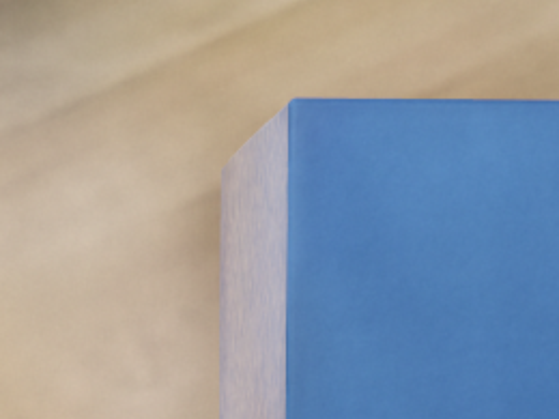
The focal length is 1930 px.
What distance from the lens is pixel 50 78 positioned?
0.226 metres

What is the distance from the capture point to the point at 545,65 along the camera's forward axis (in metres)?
0.232

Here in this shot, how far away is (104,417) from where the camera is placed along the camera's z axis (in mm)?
224

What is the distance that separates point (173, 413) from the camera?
22.5 centimetres

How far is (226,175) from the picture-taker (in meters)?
0.217

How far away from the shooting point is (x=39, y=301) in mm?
224
